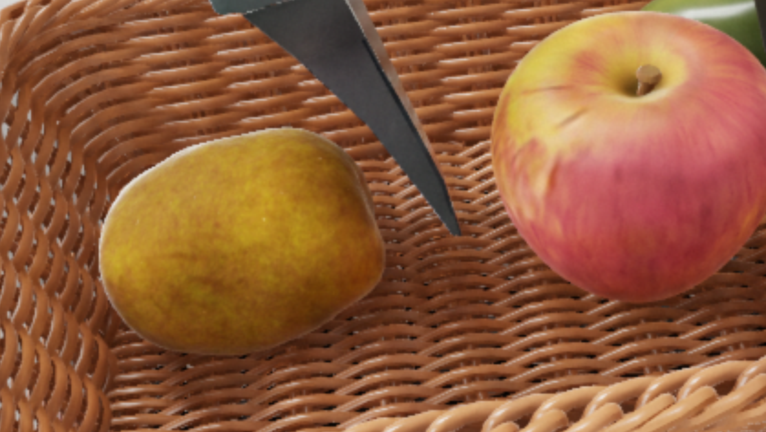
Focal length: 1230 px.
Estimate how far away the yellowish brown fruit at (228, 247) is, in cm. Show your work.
Actual size ≈ 6.8 cm
Endpoints: (102, 278), (374, 212)
Size in the image = √((374 - 102)² + (278 - 212)²) = 280 px
Distance = focal length × actual size / size in the image = 1230 × 6.8 / 280 = 29.9 cm
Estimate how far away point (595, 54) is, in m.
0.30
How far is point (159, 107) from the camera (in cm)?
37.3
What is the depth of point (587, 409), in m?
0.24
